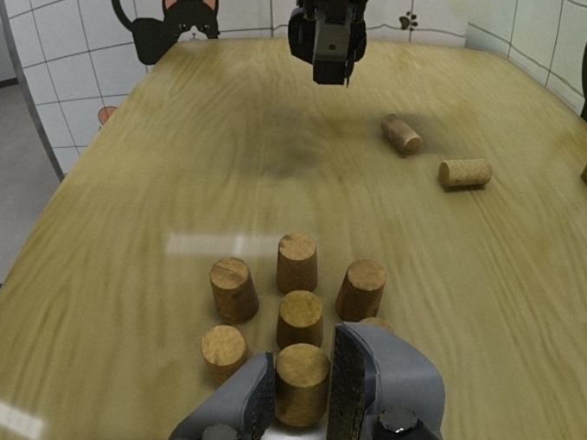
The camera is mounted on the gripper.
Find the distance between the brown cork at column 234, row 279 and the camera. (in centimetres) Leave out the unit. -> 14.0
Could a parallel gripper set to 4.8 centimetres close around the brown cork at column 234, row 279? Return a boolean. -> True
